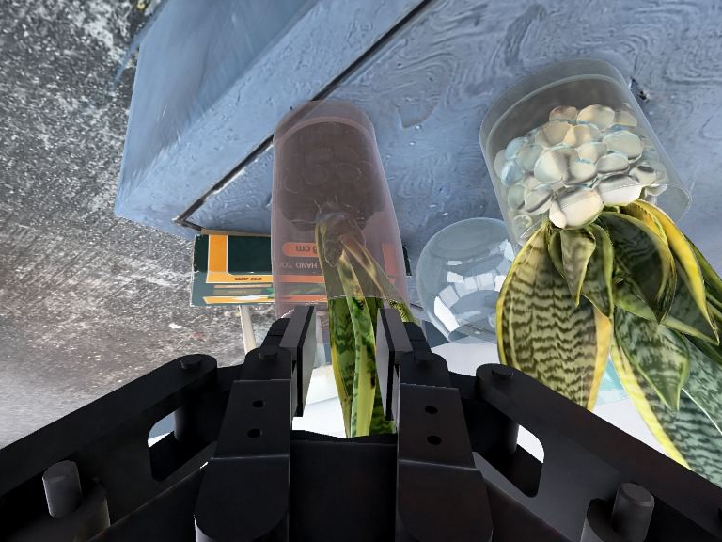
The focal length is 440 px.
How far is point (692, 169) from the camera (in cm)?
53.9
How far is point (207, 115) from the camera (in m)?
0.39
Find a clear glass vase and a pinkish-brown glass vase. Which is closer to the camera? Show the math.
Clear glass vase: at (547, 146), depth ≈ 35.3 cm
Pinkish-brown glass vase: at (323, 253), depth ≈ 31.3 cm
Compare the depths: 31.3 < 35.3
Closer: pinkish-brown glass vase
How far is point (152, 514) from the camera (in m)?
0.07
